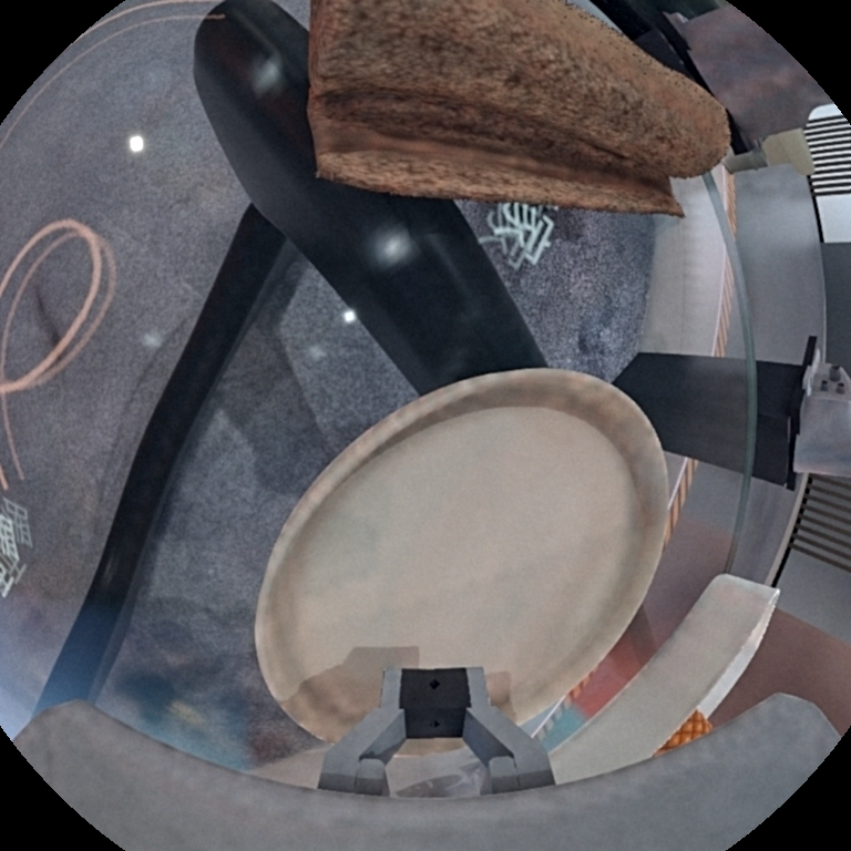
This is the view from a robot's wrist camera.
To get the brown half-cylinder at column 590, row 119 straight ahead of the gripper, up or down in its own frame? up
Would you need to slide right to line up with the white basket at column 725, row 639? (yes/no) yes
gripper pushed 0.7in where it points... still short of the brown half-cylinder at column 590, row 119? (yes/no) yes
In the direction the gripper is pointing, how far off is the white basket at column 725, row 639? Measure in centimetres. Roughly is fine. 8cm
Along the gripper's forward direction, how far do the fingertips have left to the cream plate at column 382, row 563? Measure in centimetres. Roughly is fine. 3cm
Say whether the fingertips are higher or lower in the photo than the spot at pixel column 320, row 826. higher
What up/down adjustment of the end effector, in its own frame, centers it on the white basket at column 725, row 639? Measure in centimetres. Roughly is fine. down 13cm
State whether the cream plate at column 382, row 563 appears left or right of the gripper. left
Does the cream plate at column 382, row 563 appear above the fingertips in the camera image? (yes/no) yes
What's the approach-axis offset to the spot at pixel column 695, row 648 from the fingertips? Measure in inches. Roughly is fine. 4in
